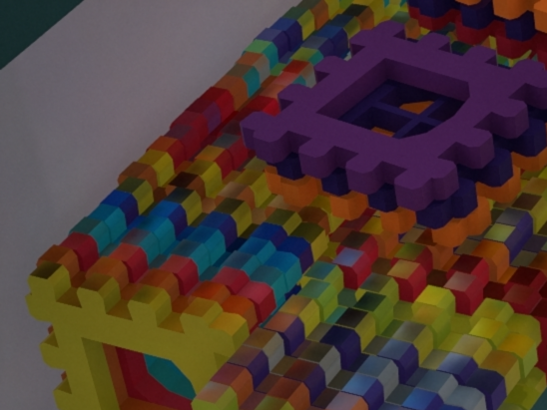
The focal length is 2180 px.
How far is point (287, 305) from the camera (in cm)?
39.2
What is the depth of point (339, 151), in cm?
40.4
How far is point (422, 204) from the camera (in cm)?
39.2
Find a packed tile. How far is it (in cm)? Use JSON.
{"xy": [528, 353], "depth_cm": 37.6}
